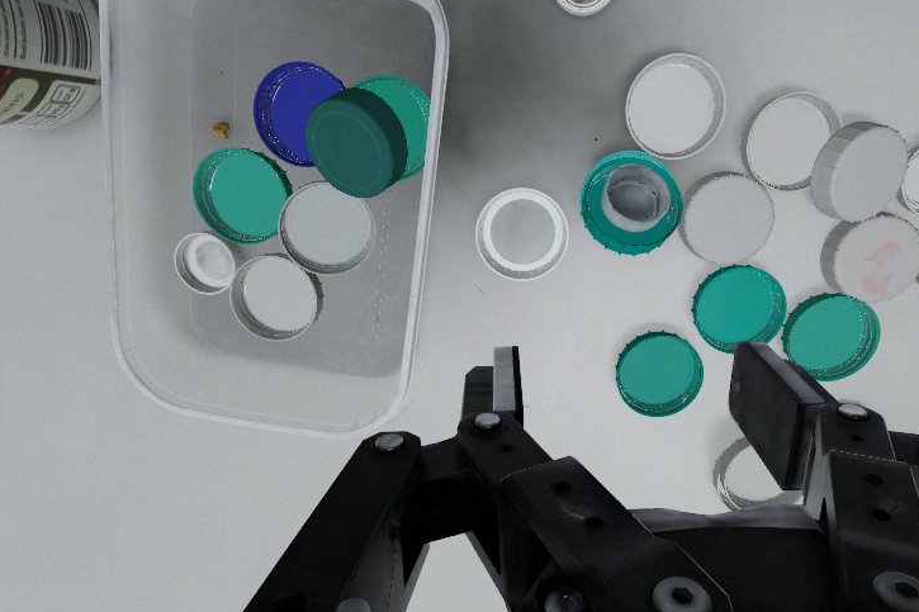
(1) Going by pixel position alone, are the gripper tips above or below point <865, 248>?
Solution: The gripper tips appear below point <865, 248> in the image.
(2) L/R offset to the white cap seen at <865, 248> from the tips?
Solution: Roughly 12.4 centimeters right.
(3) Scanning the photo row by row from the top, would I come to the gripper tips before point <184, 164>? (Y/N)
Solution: N.
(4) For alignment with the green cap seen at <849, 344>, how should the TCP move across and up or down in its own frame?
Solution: Move the gripper 13.0 centimeters right and 3.8 centimeters down.
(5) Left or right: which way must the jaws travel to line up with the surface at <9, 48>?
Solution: Should be left.
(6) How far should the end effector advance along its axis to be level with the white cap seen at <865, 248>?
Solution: 10.1 centimeters forward.
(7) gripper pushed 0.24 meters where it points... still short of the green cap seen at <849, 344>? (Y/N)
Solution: N.
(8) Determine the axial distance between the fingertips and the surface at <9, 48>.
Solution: Around 8.5 centimeters forward.
